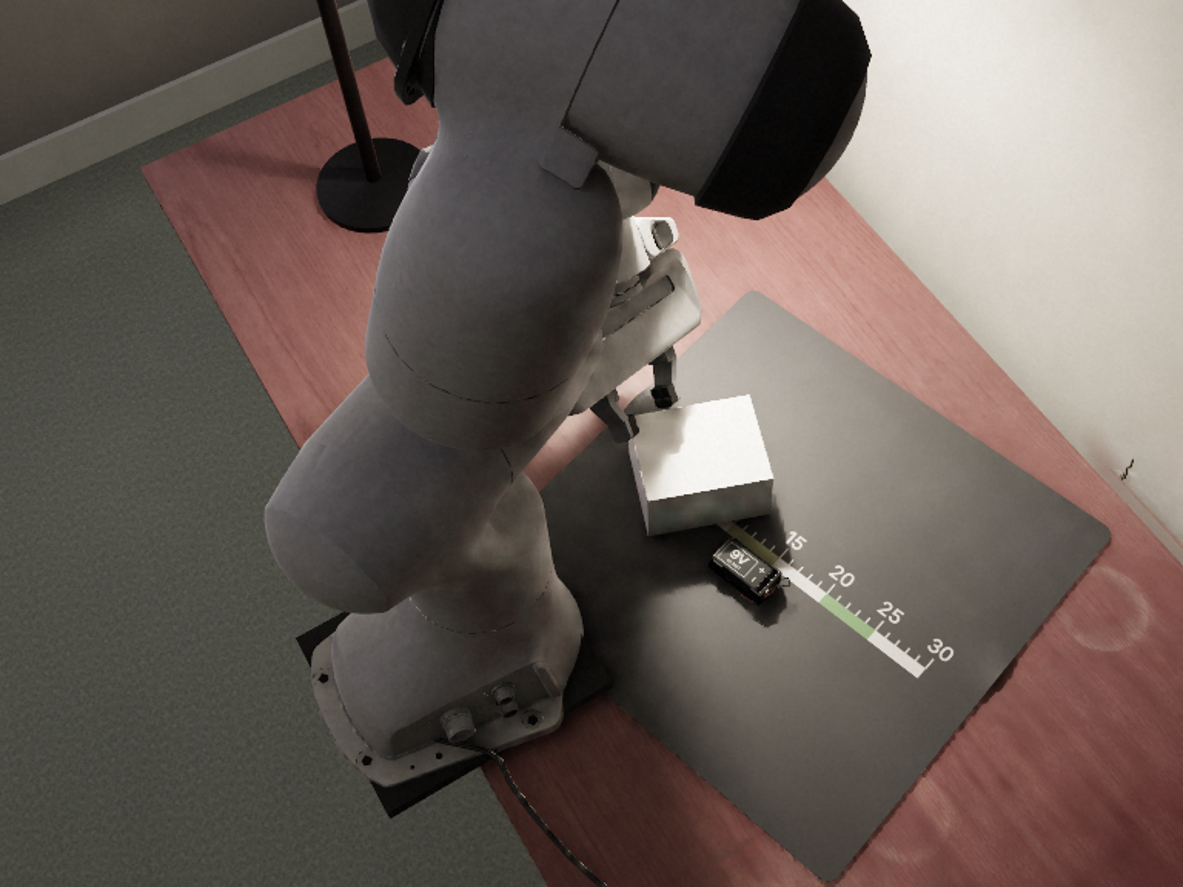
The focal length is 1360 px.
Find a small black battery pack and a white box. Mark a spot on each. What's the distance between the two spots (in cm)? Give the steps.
Small black battery pack: at (757, 585), depth ~ 112.2 cm
White box: at (729, 464), depth ~ 113.3 cm
Gap in the image plane ~ 10.3 cm
Depth gap = 113.3 - 112.2 = 1.1 cm
Straight-line distance = sqrt(gap in the image plane**2 + depth gap**2) = sqrt(10.3**2 + 1.1**2) = 10.4 cm
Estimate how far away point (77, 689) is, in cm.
192.6
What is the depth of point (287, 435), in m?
2.124
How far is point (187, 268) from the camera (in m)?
2.299
